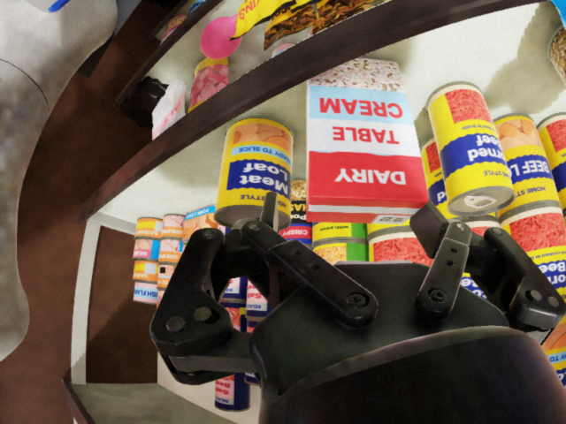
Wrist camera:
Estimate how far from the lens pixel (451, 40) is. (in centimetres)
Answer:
14.0 centimetres.
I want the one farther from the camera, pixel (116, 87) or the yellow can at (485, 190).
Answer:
Pixel (116, 87).
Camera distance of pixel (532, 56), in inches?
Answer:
5.0 inches.
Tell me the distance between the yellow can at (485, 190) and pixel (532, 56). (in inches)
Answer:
4.6 inches.
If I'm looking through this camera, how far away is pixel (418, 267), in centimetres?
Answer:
9.3 centimetres.
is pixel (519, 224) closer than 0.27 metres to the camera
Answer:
Yes.
